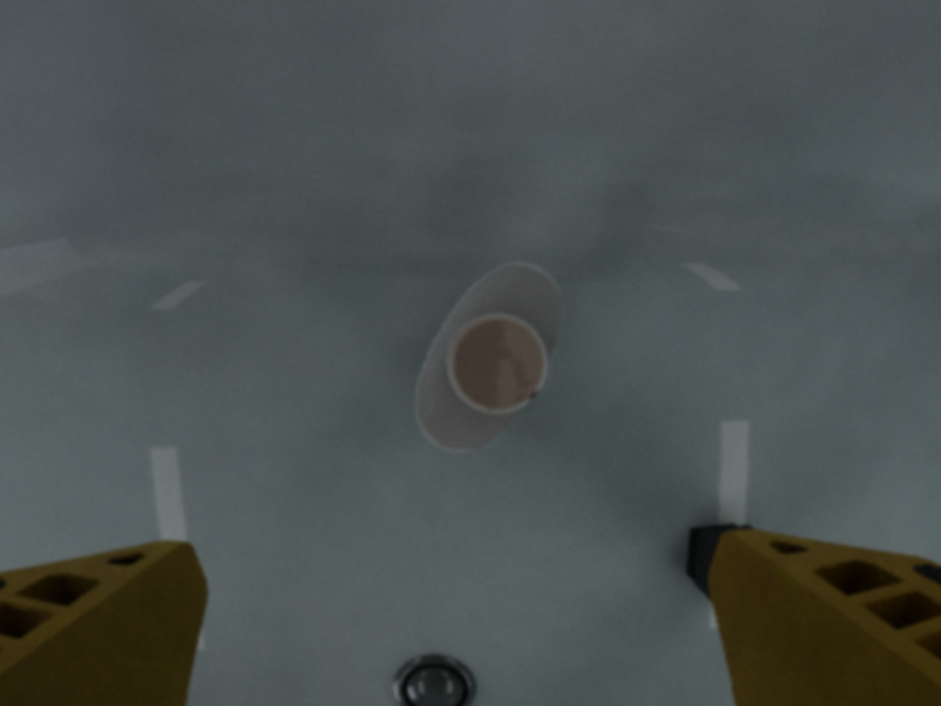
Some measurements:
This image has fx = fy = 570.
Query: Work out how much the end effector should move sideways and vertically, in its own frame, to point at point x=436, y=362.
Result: left: 0.2 inches, then down: 0.4 inches
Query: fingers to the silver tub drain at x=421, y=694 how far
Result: approx. 14.4 inches
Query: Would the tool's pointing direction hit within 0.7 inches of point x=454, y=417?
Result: no
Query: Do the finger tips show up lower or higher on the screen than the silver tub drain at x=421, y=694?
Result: higher
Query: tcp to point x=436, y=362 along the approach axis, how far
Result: approx. 4.3 inches
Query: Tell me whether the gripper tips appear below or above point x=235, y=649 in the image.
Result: above
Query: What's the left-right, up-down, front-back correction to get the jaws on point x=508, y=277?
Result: right: 0.7 inches, then up: 0.6 inches, then forward: 4.7 inches
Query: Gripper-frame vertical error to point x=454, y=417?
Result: down: 1.1 inches
